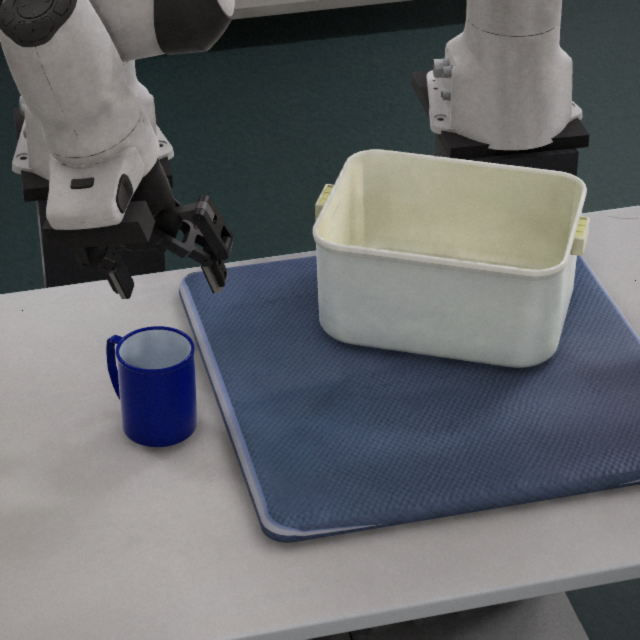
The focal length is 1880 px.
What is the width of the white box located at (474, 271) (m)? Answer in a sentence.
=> Width-wise, the white box located at (474, 271) comes in at 0.26 metres.
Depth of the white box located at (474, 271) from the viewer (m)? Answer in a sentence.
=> The photo places the white box located at (474, 271) at a depth of 1.77 metres.
